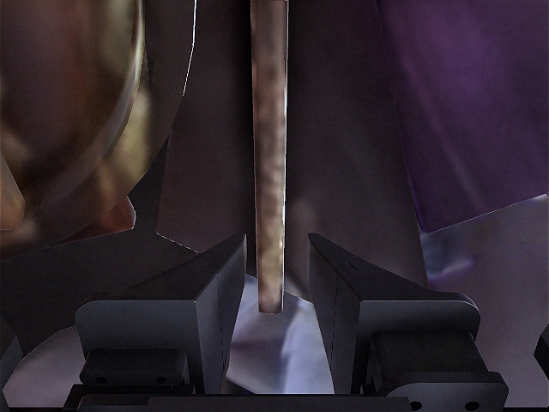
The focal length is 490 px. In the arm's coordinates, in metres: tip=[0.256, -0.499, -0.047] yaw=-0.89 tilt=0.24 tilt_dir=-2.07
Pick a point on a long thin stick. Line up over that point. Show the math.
Long thin stick: at (270, 226)
Where the gripper would land: (266, 168)
Offset right in the picture: about 0.001 m
Offset up in the picture: about -0.033 m
Picture right, in the arm's axes = (cos(yaw), sin(yaw)) = (cos(-0.89), sin(-0.89)) = (0.629, -0.777)
Picture up, in the arm's axes = (-sin(yaw), cos(yaw)) = (0.777, 0.629)
Move = offset right * picture right + offset up * picture up = 0.001 * (0.629, -0.777) + (-0.033) * (0.777, 0.629) = (-0.025, -0.022) m
Target = tip + move = (0.256, -0.499) + (-0.025, -0.022) = (0.231, -0.521) m
Distance to move = sqrt((-0.025)^2 + (-0.022)^2) = 0.033 m
Already lined up (within 0.02 m)? 0.033 >= 0.02, so no
